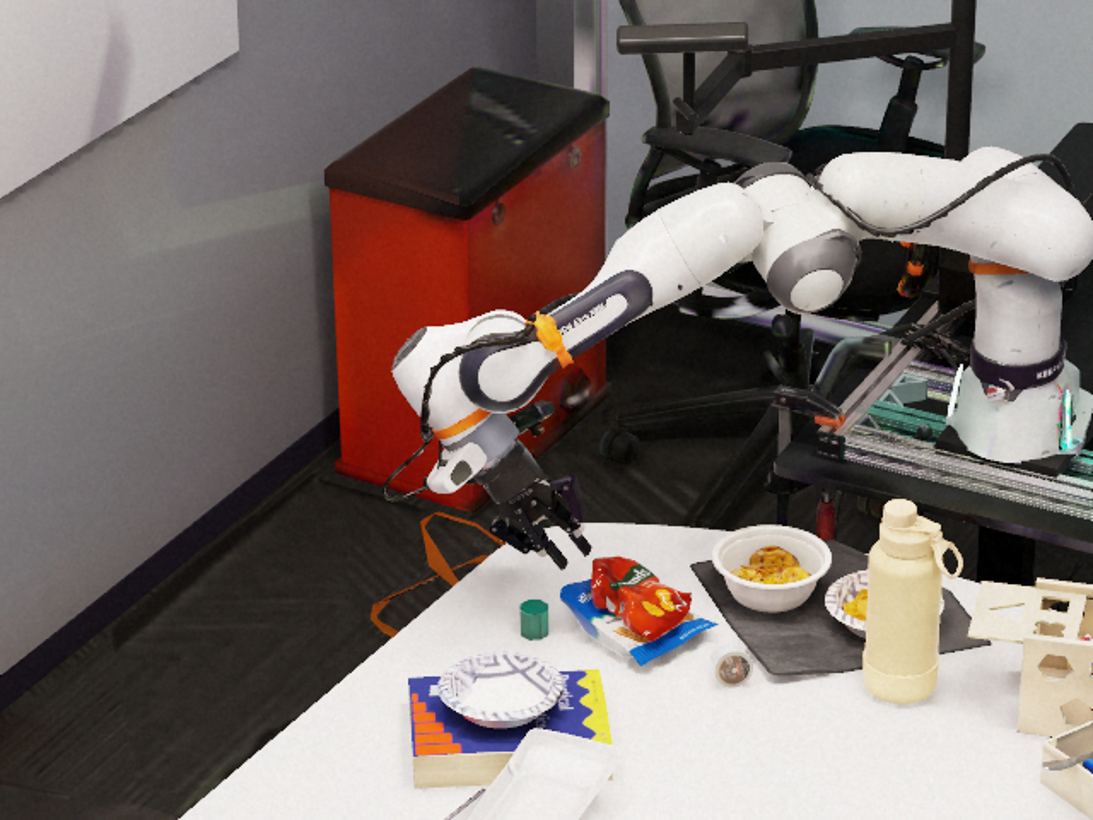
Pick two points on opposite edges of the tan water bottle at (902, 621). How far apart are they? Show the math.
Real size ~ 9.0 cm
Opposite edges: (866, 620), (939, 624)
Size in the image = sqrt((939 - 866)**2 + (624 - 620)**2) = 73 px
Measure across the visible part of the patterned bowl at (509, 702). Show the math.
Real size ~ 15.3 cm
Opposite edges: (437, 689), (563, 689)
Size in the image = 563 - 437 = 126 px
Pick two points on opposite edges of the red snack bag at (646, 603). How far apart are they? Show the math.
Real size ~ 12.9 cm
Opposite edges: (592, 572), (679, 623)
Size in the image = sqrt((679 - 592)**2 + (623 - 572)**2) = 101 px
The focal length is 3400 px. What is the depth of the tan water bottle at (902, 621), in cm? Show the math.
Distance from the camera = focal length * real size / size in the image = 3400 * 9.0 / 73 = 419.2 cm
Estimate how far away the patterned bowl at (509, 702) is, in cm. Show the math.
Distance from the camera = focal length * real size / size in the image = 3400 * 15.3 / 126 = 412.9 cm
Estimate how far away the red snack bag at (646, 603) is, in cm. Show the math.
Distance from the camera = focal length * real size / size in the image = 3400 * 12.9 / 101 = 434.3 cm
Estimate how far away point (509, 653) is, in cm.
421.5
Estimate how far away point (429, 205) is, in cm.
584.8
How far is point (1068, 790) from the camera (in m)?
4.057
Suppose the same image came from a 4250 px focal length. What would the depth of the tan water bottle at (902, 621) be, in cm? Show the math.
Distance from the camera = focal length * real size / size in the image = 4250 * 9.0 / 73 = 524.0 cm
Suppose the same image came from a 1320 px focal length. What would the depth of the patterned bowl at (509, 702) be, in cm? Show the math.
Distance from the camera = focal length * real size / size in the image = 1320 * 15.3 / 126 = 160.3 cm
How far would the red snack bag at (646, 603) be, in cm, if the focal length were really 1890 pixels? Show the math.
Distance from the camera = focal length * real size / size in the image = 1890 * 12.9 / 101 = 241.4 cm
